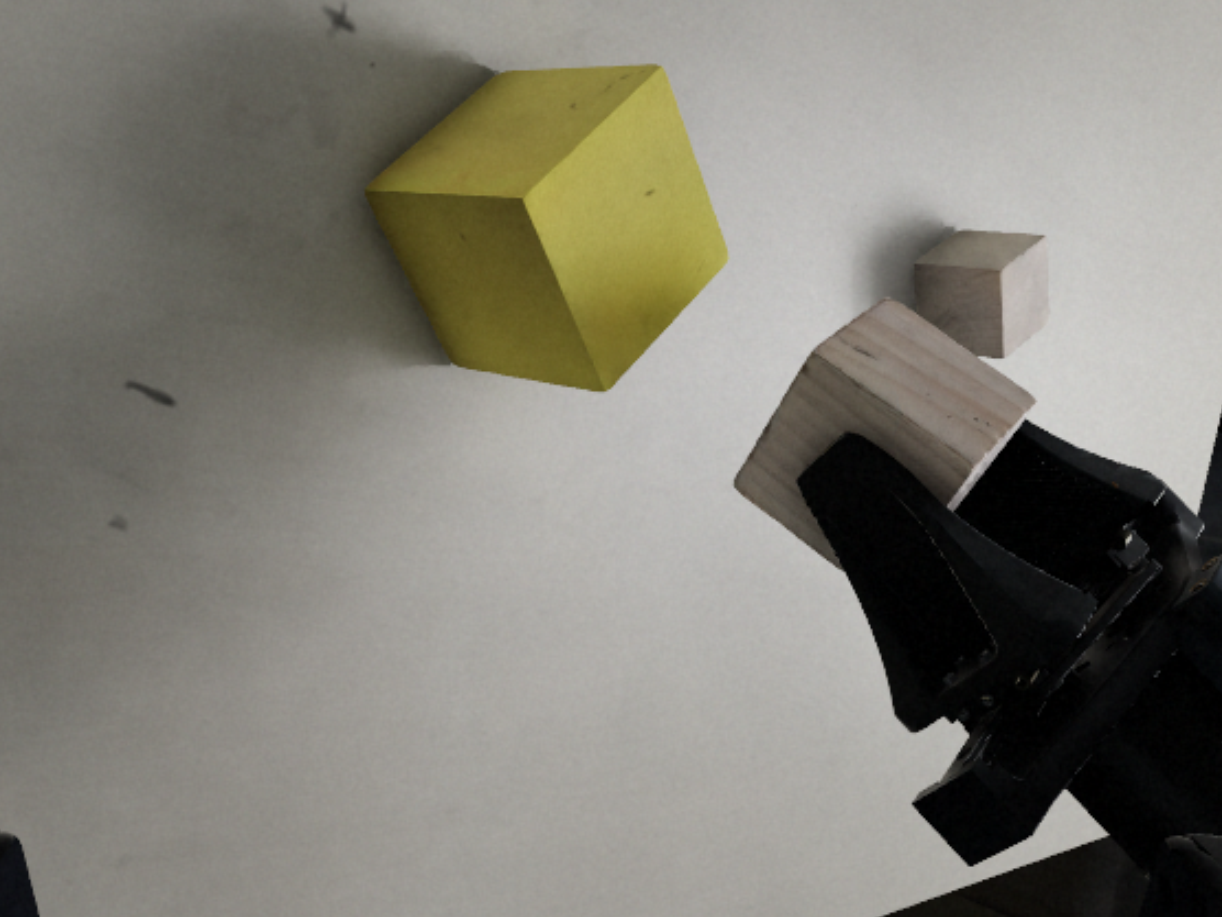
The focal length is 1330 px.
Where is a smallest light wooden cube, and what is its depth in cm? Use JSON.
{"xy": [976, 300], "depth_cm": 54.0}
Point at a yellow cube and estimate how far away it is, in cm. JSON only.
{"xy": [513, 231], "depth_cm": 32.2}
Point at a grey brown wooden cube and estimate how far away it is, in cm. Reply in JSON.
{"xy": [950, 401], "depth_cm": 33.9}
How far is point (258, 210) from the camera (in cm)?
33.1
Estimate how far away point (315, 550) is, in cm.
36.5
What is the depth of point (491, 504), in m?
0.410
